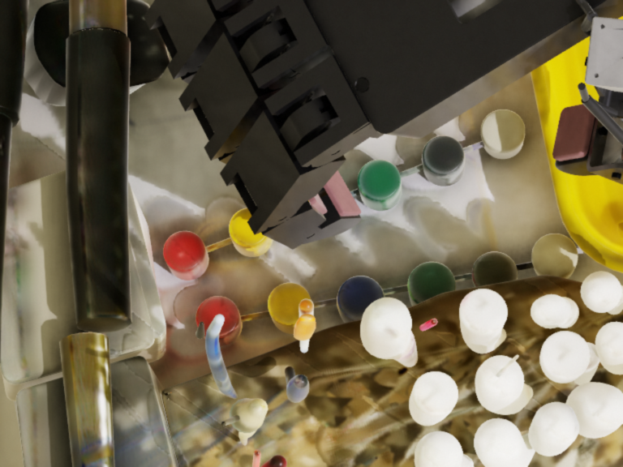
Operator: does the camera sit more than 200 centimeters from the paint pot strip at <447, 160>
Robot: Nope.
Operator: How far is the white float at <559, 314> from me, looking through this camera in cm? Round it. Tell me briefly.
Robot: Somewhere near 96 centimeters.
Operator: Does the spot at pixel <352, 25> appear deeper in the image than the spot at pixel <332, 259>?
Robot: Nope.
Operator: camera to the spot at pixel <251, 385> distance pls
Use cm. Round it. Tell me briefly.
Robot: Roughly 102 centimeters.
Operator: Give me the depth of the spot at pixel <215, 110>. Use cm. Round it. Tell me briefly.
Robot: Roughly 95 centimeters from the viewpoint.
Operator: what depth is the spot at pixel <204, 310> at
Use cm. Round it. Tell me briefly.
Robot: About 106 centimeters.
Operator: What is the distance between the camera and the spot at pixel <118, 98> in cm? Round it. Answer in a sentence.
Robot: The depth is 101 centimeters.
